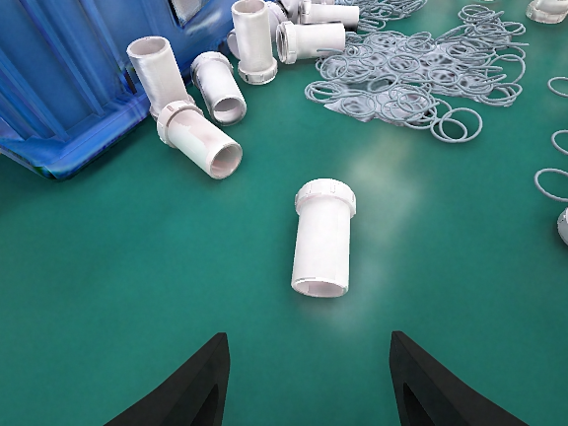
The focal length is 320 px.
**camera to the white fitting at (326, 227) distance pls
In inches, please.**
The camera is 5.5 in from the white fitting at (326, 227).

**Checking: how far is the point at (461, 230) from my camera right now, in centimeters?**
I'd say 16.4 cm.

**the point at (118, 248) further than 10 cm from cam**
yes

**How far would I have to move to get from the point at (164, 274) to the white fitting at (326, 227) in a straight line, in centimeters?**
The distance is about 8.4 cm.

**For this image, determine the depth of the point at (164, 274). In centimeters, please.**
It's roughly 16.2 cm from the lens.

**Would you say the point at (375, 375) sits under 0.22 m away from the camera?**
yes

